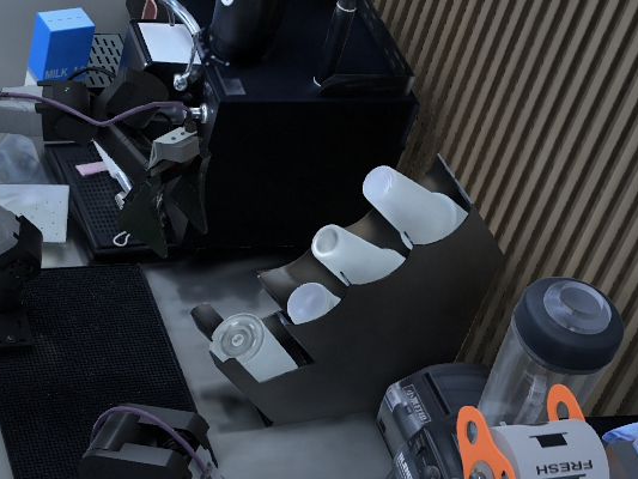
How far from the camera would you say pixel (x=87, y=256) is? I need it in metres. Answer in JSON.
Answer:
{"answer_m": 2.55}
Depth reading at pixel (x=479, y=187)? I need it in metres. Answer in JSON.
Answer:
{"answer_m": 2.49}
Looking at this photo, what's the depth of pixel (x=181, y=273)? I need it in metres. Answer in JSON.
Answer:
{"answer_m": 2.58}
